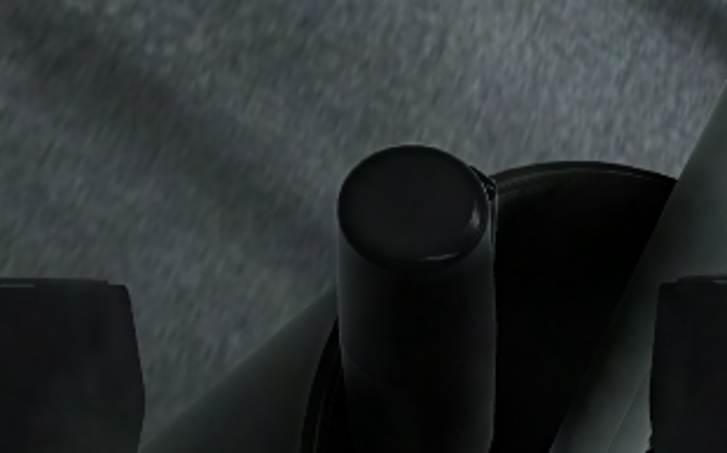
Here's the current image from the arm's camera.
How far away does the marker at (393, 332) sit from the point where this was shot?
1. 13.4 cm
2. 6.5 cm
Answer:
1
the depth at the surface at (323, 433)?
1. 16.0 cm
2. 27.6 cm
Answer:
1
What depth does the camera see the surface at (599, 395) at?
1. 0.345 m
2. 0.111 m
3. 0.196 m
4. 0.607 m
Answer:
3
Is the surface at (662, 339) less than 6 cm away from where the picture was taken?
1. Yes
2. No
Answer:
2
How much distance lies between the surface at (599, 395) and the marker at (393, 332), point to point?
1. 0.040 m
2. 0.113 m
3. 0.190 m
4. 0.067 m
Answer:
4
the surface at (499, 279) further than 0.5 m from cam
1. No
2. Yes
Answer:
1
